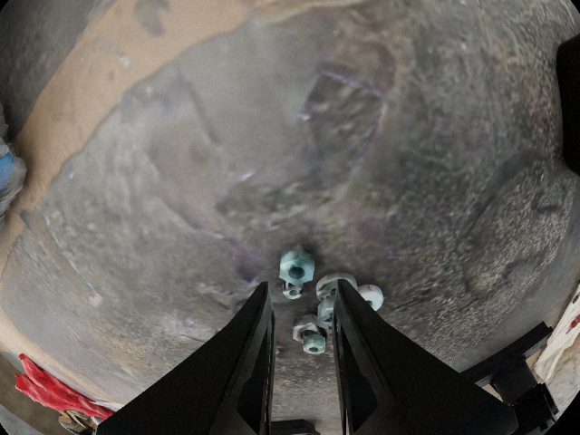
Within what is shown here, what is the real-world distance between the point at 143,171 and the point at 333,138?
87 mm

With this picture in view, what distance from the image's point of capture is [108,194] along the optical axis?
105mm

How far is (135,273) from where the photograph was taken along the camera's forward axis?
13.0 centimetres

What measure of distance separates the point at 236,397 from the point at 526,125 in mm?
177

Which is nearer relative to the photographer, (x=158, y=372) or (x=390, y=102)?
(x=390, y=102)

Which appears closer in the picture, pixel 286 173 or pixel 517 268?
pixel 286 173

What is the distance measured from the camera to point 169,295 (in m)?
0.139

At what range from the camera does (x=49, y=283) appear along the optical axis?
14.6cm

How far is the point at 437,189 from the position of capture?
0.105 meters

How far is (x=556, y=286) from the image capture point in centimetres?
17.6

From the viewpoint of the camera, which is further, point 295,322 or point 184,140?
point 295,322

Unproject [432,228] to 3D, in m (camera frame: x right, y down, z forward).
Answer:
(0.076, 0.006, 0.115)

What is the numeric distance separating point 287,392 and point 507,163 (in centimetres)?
28.1

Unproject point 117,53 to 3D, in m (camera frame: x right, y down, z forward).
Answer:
(-0.078, -0.074, 0.074)

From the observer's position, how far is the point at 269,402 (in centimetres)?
7.0

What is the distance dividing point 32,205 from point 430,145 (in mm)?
253

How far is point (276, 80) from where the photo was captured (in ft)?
0.275
